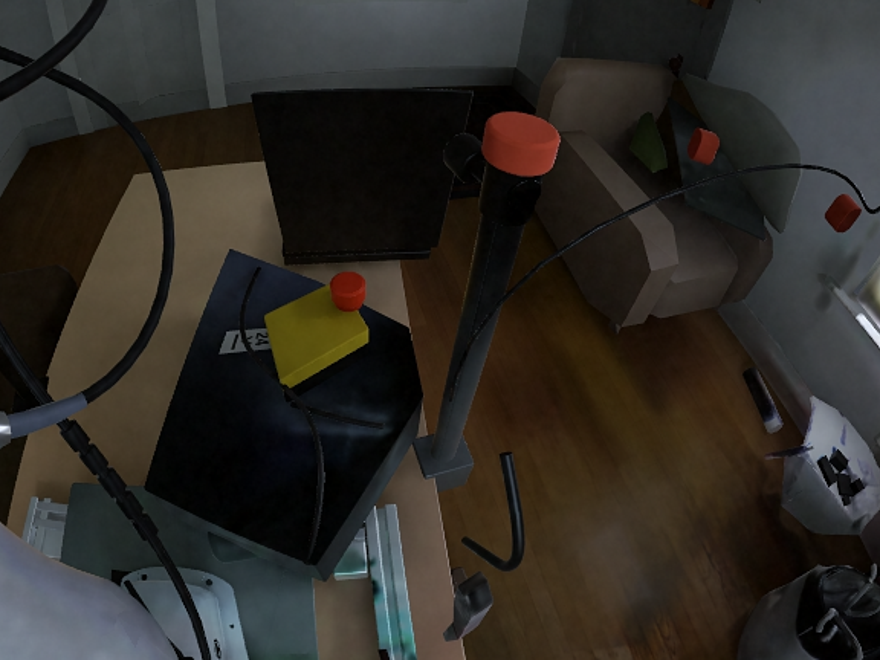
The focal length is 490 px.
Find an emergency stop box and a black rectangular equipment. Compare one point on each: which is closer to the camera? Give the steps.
Emergency stop box: pixel (324, 323), depth ≈ 52.3 cm
Black rectangular equipment: pixel (329, 257), depth ≈ 85.1 cm
Comparison: 52.3 < 85.1
Closer: emergency stop box
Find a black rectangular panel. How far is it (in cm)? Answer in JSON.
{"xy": [344, 159], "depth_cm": 63.6}
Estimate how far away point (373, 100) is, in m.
0.550
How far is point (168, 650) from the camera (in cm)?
15.7
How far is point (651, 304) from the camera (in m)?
1.580
